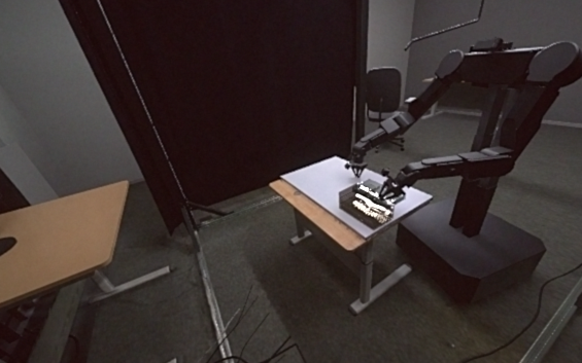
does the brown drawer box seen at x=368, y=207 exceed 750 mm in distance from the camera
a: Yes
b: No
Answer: a: Yes
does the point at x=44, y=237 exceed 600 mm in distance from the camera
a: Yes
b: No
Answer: a: Yes
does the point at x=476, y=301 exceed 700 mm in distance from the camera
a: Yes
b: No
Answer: a: Yes
